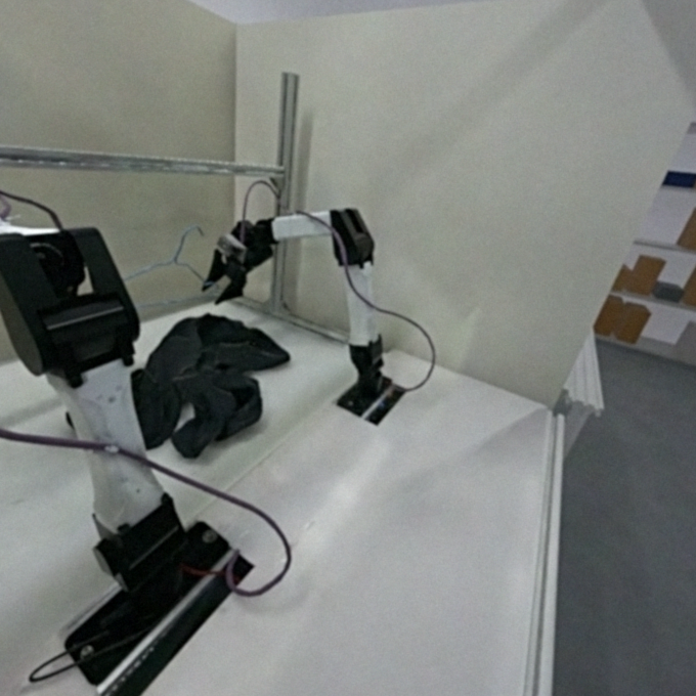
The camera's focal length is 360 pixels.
> Along the viewing direction, how far away is the black trousers @ x=204, y=384? Measure in millimetres. Just the number.
743
> Along the viewing direction, how far away is the spot at pixel x=178, y=73? Measure in millimetres. Just the number.
1004
> Along the viewing direction, how far away is the spot at pixel x=123, y=538? Measure in millimetres. Just the number.
388
